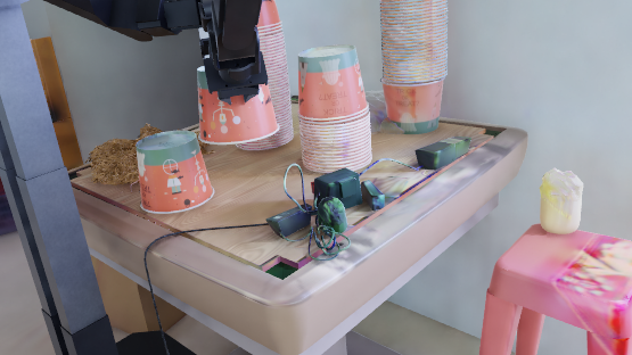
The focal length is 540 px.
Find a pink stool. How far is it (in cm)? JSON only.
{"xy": [581, 294], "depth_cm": 101.7}
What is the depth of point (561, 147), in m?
1.38
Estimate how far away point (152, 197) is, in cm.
112.8
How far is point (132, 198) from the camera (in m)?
1.23
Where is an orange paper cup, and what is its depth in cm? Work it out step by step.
Position in the image: (189, 186)
Endpoints: (139, 174), (206, 169)
Size in the image = sqrt((206 - 139)^2 + (174 - 169)^2) = 67 px
Actual size ≈ 14.0 cm
Distance from the camera = focal length * actual size / size in the image = 540 * 14.0 / 67 = 112.8 cm
